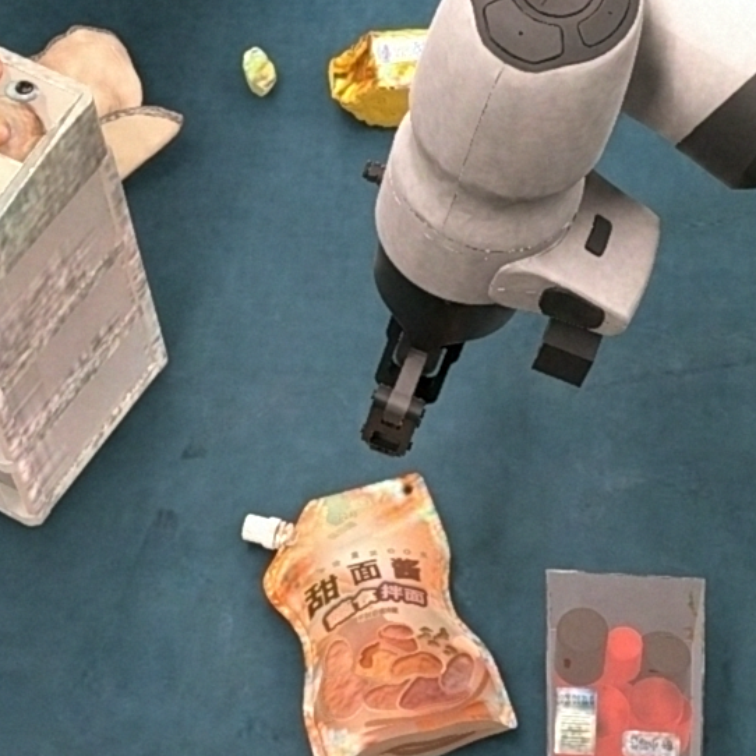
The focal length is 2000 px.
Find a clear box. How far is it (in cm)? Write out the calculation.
Location: (650, 675)
Endpoints: (547, 698), (702, 698)
Apparent size = 702 − 547 = 155 px
Physical size ≈ 8.0 cm
Distance from the camera = focal length × physical size ÷ apparent size = 2000 × 8.0 ÷ 155 = 103.2 cm
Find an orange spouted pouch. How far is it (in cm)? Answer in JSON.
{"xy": [392, 571], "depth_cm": 112.1}
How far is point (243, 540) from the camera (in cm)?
116.7
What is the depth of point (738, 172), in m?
0.88
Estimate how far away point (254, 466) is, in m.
1.19
